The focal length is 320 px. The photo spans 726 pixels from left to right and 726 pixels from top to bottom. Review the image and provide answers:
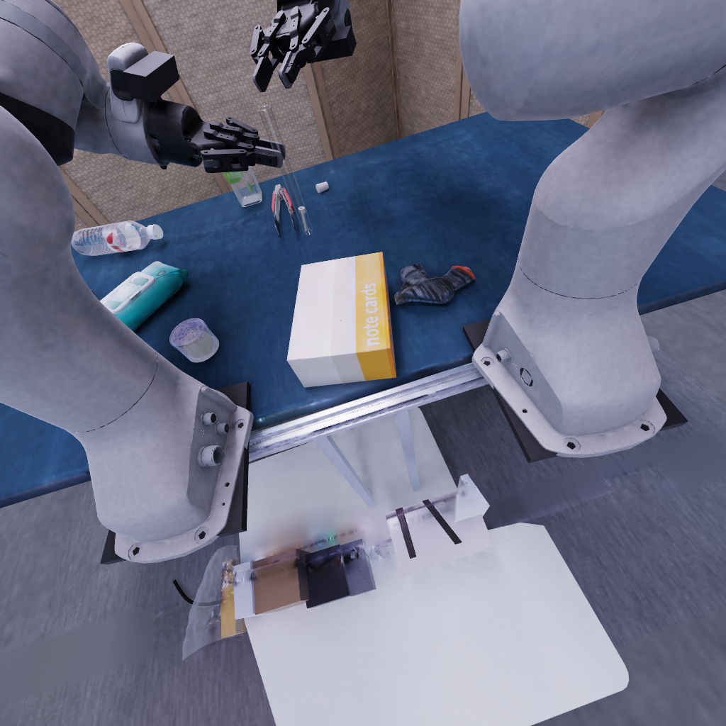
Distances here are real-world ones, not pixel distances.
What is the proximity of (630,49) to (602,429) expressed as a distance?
31.8 cm

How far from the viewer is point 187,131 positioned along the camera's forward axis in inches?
17.52

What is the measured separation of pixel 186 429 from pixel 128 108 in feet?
1.37

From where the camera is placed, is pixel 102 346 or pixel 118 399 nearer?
pixel 102 346

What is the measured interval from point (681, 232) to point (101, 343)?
0.79 metres

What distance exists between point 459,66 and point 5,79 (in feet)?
3.96

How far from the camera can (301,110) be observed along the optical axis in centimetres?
116.9

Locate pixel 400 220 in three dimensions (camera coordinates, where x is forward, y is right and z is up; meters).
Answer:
(0.666, 0.078, 0.294)

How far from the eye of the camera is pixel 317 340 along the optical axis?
426 millimetres

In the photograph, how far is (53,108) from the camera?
35.3 centimetres

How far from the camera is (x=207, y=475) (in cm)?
37.7

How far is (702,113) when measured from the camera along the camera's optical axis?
0.20 meters

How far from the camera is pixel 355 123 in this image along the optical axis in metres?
1.32

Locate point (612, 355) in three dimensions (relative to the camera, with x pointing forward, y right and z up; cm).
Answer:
(31.1, 24.1, 0.7)

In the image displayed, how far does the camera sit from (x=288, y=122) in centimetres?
119.6

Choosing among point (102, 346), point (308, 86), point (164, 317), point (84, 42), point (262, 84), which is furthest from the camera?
point (308, 86)

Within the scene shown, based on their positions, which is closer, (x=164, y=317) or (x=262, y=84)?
(x=262, y=84)
